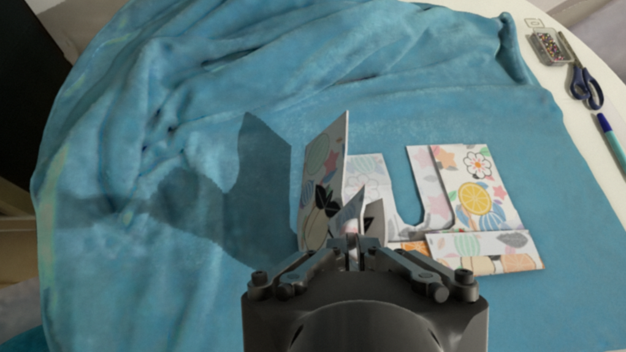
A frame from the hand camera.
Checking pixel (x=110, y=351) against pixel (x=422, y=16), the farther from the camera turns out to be pixel (x=422, y=16).
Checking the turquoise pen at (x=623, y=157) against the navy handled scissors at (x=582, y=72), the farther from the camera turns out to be the navy handled scissors.
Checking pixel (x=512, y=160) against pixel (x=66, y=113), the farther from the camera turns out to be pixel (x=512, y=160).
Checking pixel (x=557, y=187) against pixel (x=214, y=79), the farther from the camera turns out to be pixel (x=557, y=187).
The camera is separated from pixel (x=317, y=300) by 0.120 m.
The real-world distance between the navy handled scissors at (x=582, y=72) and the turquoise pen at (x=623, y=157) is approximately 0.188 m.
